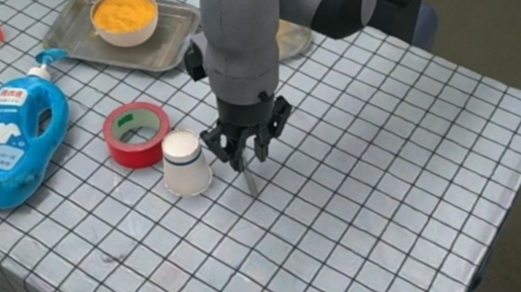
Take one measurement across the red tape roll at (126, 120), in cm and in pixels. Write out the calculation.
True span ≈ 9.6 cm
Edge pixels: (107, 145), (169, 124)
Span in pixels = √((169 − 107)² + (145 − 124)²) = 65 px
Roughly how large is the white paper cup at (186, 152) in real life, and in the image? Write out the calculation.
True span ≈ 10.1 cm
Edge pixels: (186, 129), (188, 196)
Span in pixels = √((188 − 186)² + (196 − 129)²) = 67 px
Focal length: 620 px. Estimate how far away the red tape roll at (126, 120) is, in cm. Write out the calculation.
Depth = focal length × true span / span in pixels = 620 × 9.6 / 65 = 91.6 cm
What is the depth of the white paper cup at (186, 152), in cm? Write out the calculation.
Depth = focal length × true span / span in pixels = 620 × 10.1 / 67 = 93.5 cm
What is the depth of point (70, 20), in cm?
112.7
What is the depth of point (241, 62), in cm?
69.8
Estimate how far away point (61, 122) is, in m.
0.933
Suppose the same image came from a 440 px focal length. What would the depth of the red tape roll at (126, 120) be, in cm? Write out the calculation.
Depth = focal length × true span / span in pixels = 440 × 9.6 / 65 = 65.0 cm
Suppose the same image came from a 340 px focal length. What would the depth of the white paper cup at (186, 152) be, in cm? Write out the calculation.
Depth = focal length × true span / span in pixels = 340 × 10.1 / 67 = 51.3 cm
